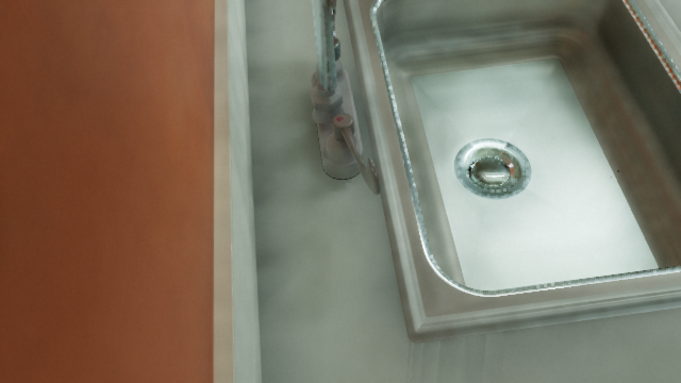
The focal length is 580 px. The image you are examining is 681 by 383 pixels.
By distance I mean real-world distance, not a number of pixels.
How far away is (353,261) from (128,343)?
30.5 cm

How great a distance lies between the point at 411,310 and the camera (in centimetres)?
48.7

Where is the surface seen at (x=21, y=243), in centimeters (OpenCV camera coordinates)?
(-8.8, 1.4, 16.0)

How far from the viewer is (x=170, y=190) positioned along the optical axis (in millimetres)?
321

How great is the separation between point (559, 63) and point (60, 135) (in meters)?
0.736

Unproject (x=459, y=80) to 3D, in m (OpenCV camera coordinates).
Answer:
(0.160, -0.150, 0.788)

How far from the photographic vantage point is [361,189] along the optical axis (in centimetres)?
56.2

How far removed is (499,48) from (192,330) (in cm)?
62.9

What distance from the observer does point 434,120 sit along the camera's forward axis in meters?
0.751

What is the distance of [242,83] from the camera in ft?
1.952

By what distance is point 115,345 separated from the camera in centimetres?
21.6

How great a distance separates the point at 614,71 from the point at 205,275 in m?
0.598

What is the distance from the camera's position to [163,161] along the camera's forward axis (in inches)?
12.35

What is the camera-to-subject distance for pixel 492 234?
2.140ft

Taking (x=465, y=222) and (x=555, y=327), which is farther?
(x=465, y=222)

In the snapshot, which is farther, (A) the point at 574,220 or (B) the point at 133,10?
(A) the point at 574,220

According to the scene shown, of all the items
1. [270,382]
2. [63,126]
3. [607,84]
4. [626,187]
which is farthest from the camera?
[607,84]
